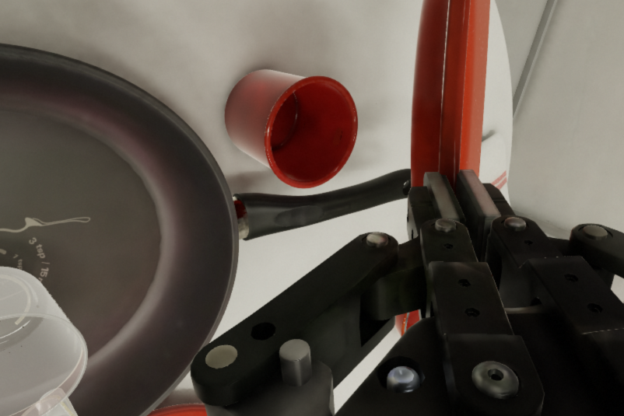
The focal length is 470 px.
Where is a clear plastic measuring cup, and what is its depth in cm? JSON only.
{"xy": [36, 386], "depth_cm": 31.9}
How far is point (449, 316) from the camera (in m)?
0.09
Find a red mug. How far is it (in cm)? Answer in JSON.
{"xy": [289, 140], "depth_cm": 46.1}
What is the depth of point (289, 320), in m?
0.09
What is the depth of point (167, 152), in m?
0.36
